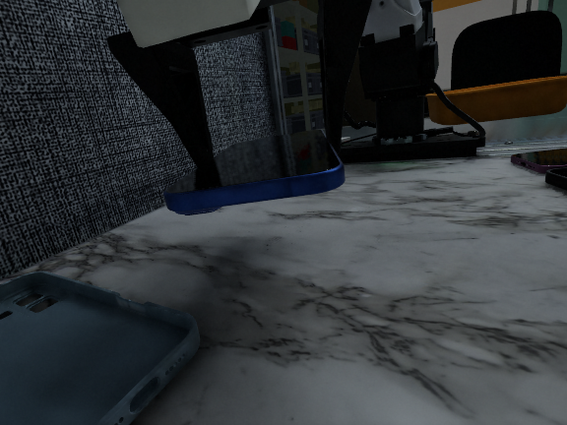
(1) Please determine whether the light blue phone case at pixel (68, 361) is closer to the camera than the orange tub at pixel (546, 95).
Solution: Yes.
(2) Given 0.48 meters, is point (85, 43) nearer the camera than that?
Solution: Yes.
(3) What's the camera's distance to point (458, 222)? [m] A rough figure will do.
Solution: 0.23 meters.
